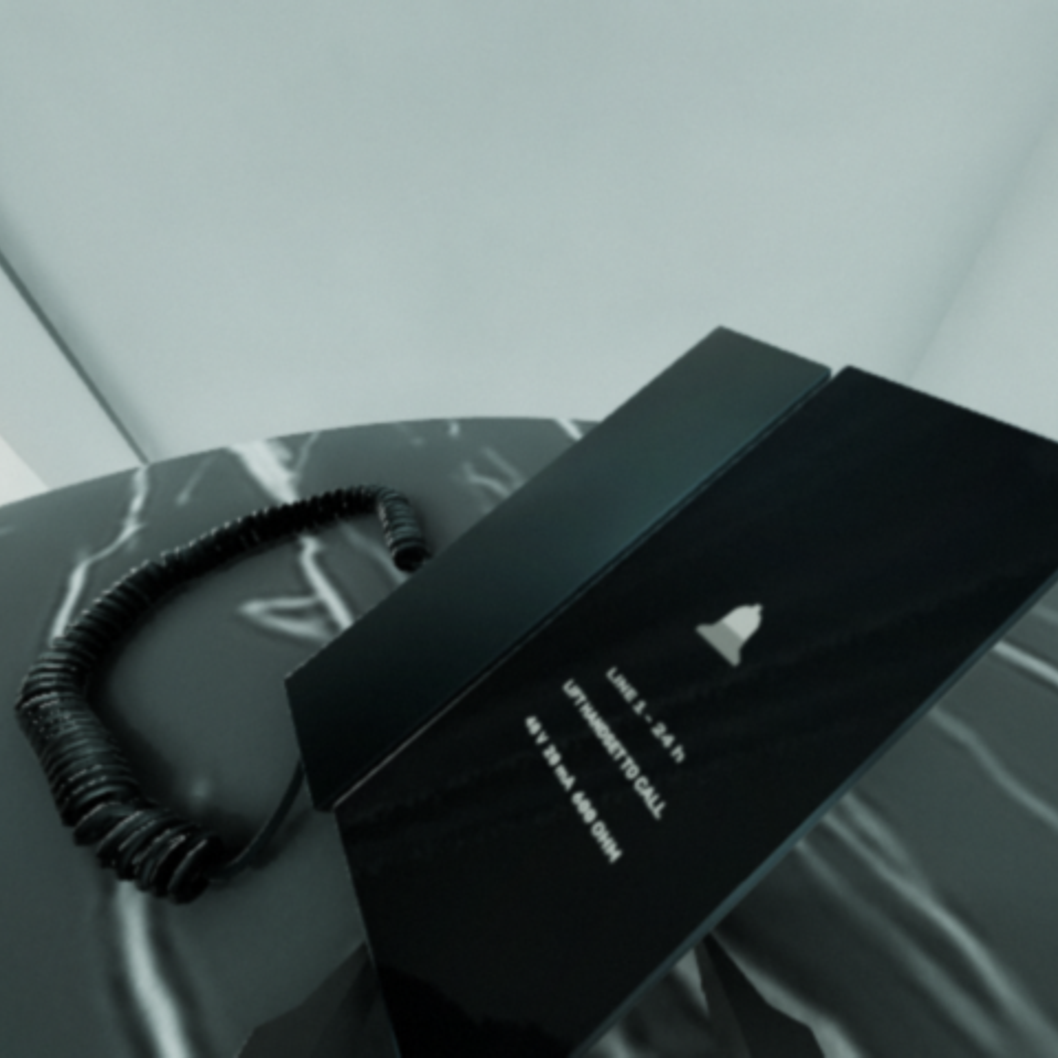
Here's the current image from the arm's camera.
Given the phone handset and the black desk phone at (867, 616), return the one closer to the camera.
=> The black desk phone.
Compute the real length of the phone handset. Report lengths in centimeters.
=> Approx. 18.9cm.
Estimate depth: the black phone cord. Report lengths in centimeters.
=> Approx. 14.1cm.
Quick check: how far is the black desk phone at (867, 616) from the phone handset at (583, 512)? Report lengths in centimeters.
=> Approx. 7.6cm.
